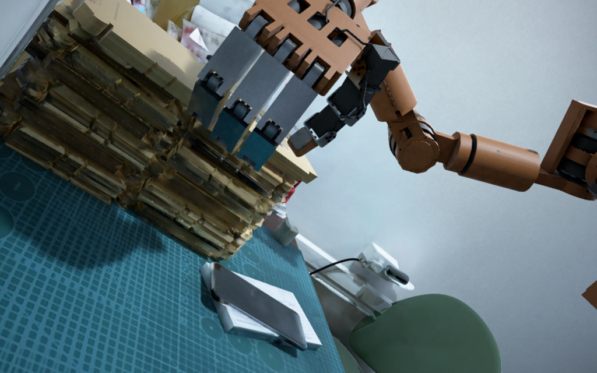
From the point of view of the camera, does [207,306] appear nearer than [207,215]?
Yes

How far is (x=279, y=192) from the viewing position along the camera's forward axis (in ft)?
2.333

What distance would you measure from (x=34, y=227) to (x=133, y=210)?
0.177 m

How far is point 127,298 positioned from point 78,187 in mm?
182

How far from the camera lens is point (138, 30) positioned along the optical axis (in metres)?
0.630

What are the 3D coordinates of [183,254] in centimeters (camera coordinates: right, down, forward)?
(-16.0, 9.5, 68.5)

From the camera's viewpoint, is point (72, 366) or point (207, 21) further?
point (207, 21)

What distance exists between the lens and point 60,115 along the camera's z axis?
1.904 feet

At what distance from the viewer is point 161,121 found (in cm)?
62.3

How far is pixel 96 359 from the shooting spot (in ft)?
1.416

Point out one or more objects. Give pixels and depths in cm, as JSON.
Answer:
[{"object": "dark grey phone", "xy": [274, 312], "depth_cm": 70.0}, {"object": "white rectangular slab", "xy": [229, 322], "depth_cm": 61.3}]

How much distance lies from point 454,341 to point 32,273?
116.2cm

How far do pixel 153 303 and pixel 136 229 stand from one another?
0.431 feet

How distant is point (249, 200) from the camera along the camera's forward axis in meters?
0.698

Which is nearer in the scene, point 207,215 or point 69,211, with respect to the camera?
point 69,211

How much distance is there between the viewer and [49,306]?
0.440 metres

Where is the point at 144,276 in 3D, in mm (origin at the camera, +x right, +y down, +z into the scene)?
(-181, 106, 579)

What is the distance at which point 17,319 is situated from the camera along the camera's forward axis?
405 millimetres
